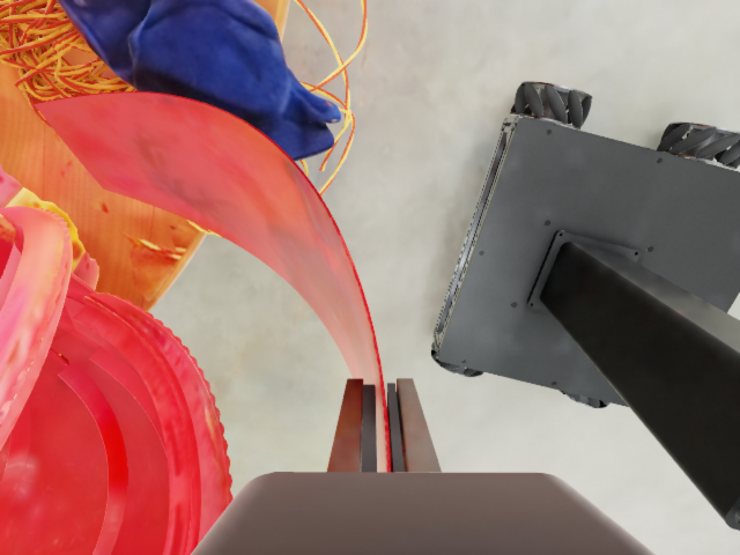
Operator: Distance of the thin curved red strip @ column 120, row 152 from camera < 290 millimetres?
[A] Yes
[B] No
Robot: [A] Yes
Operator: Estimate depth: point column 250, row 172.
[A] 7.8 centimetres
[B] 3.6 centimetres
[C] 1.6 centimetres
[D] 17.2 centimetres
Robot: [D] 17.2 centimetres
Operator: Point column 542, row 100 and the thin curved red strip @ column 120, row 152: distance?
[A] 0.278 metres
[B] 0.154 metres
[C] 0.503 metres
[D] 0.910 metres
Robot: [D] 0.910 metres
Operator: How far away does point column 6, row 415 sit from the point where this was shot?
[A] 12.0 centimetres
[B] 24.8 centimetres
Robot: [A] 12.0 centimetres
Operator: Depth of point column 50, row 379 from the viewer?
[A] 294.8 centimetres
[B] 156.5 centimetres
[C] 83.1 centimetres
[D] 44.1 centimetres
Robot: [D] 44.1 centimetres
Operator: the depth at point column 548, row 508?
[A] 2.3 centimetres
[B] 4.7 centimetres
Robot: [A] 2.3 centimetres
